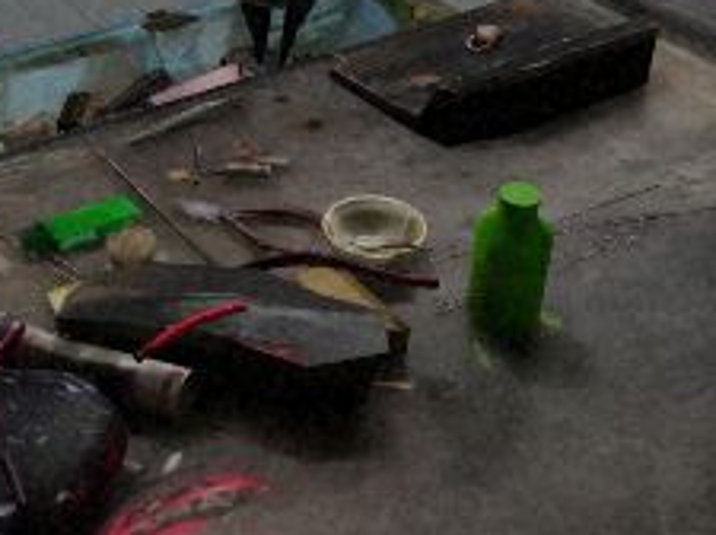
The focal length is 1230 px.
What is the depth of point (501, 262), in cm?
72.2
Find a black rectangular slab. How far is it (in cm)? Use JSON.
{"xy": [494, 97], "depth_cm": 92.9}
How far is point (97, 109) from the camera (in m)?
1.17
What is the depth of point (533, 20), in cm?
106.9
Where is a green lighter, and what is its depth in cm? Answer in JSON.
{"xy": [58, 227], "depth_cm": 83.4}
